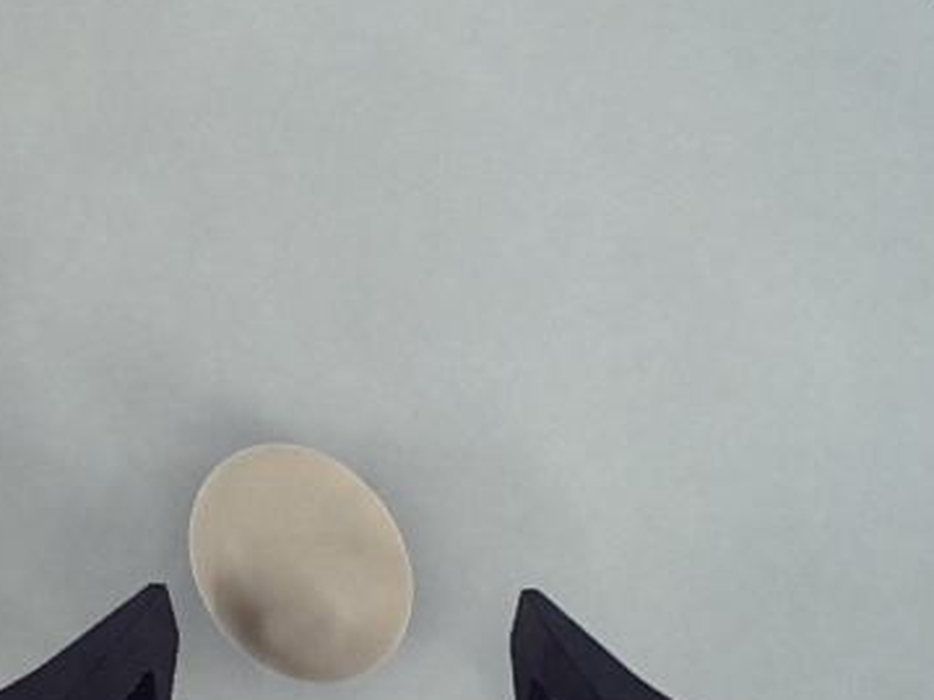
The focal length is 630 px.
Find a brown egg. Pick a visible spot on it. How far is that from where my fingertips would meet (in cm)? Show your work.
Where the fingertips would meet: at (342, 616), depth ≈ 10.1 cm
Brown egg: at (277, 597), depth ≈ 10.1 cm
Ahead = object depth - fingertip depth = 10.1 - 10.1 = 0.0 cm
Right of the fingertips ≈ -1.1 cm
Down from the fingertips ≈ -0.3 cm
Total distance = √(ahead² + right² + down²) = √(0.0² + (-1.1)² + (-0.3)²) = 1.1 cm
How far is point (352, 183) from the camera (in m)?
0.163
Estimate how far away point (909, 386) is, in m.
0.156
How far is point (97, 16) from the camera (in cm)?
17.9
